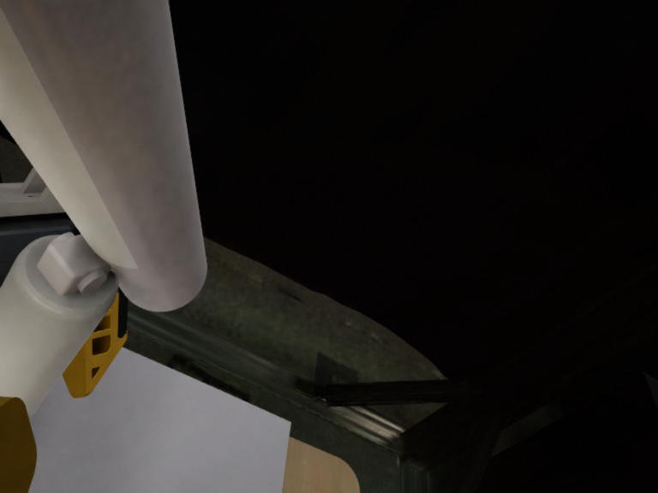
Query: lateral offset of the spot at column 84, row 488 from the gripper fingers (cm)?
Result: Left by 19.2 cm
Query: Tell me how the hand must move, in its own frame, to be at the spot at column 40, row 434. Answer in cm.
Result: Left by 22.7 cm, down by 28.0 cm, forward by 25.5 cm
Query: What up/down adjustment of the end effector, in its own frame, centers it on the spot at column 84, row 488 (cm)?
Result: Down by 31.0 cm
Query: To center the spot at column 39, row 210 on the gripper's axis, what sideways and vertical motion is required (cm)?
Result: Left by 12.3 cm, down by 4.0 cm
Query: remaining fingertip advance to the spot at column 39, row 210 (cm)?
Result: 14.6 cm
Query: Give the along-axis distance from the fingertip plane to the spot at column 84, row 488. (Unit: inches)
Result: 9.2 in
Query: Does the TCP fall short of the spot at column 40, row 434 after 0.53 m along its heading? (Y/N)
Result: N
